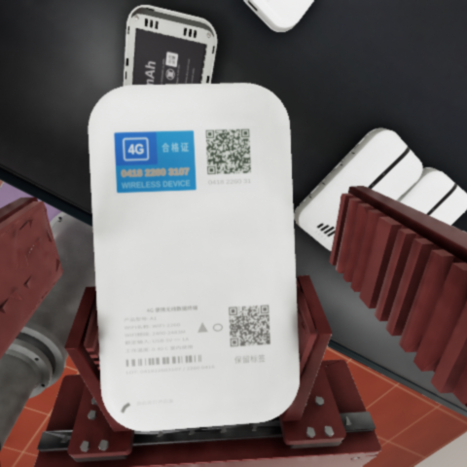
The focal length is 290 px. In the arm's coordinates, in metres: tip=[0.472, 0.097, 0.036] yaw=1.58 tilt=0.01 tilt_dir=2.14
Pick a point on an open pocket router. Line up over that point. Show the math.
Open pocket router: at (170, 22)
Going straight down, the gripper lands at: (197, 216)
Offset right in the image ≈ -0.011 m
Offset up in the image ≈ 0.079 m
Image right, in the arm's axes = (cos(yaw), sin(yaw)) = (cos(1.58), sin(1.58)) = (-0.009, 1.000)
Image up, in the arm's axes = (-sin(yaw), cos(yaw)) = (-1.000, -0.009)
Move = offset right · image right + offset up · image up = -0.011 · (-0.009, 1.000) + 0.079 · (-1.000, -0.009) = (-0.079, -0.012) m
New position = tip + move = (0.472, 0.097) + (-0.079, -0.012) = (0.393, 0.085) m
Length of the move = √((-0.079)² + (-0.012)²) = 0.080 m
Already lined up (within 0.02 m)? 0.080 ≥ 0.02, so no
